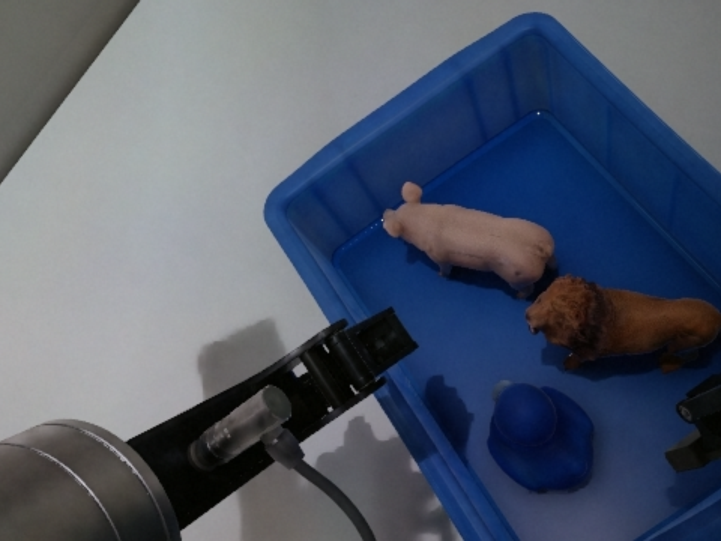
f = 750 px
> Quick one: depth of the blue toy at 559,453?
About 33.7cm.
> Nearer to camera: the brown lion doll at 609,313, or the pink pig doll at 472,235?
The brown lion doll is closer.
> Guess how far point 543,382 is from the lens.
That's 37.7cm.
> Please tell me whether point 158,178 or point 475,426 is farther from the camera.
Point 158,178 lies farther out.
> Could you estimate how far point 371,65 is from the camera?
The depth is 49.8cm.
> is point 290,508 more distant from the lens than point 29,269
no
